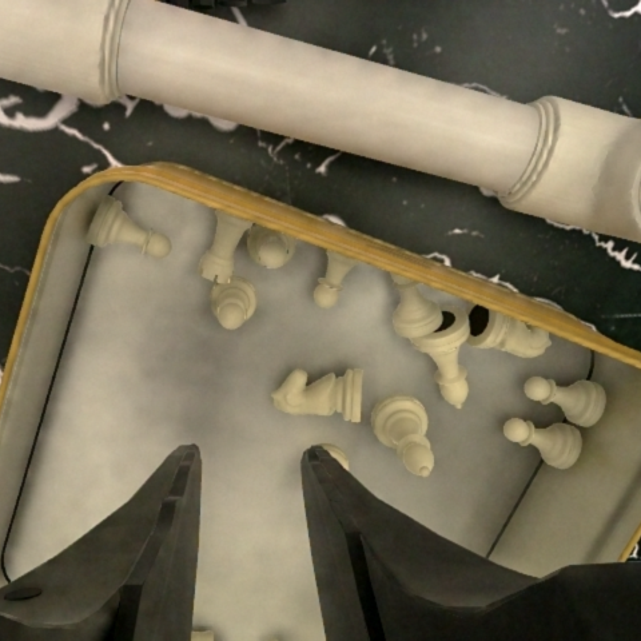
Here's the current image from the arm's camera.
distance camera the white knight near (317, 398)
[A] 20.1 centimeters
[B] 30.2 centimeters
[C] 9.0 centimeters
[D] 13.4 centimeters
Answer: [A] 20.1 centimeters
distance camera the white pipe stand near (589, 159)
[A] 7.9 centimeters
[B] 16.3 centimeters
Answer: [B] 16.3 centimeters
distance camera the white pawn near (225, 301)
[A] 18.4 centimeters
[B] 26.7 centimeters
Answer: [A] 18.4 centimeters
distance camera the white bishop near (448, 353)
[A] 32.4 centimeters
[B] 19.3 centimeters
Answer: [B] 19.3 centimeters
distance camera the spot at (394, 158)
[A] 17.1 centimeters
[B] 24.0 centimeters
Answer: [A] 17.1 centimeters
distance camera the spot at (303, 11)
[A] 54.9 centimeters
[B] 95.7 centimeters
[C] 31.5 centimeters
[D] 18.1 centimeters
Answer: [D] 18.1 centimeters
